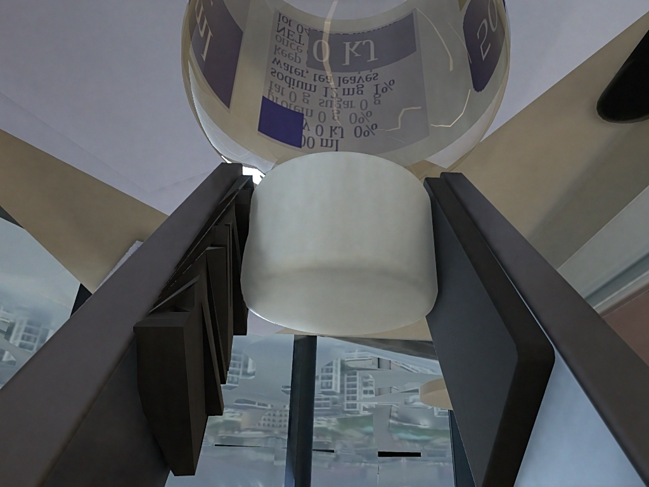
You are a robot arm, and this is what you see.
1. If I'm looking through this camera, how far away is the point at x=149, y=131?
Around 389 mm.
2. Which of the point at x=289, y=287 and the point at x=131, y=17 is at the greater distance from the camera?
The point at x=131, y=17.
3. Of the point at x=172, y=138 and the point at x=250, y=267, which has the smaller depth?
The point at x=250, y=267.
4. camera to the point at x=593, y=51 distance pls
Around 309 mm.
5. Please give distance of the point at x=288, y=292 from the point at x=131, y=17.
Around 299 mm.
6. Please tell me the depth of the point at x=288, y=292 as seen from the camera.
Around 65 mm.
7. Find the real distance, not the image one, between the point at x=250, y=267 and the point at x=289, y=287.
Around 6 mm.
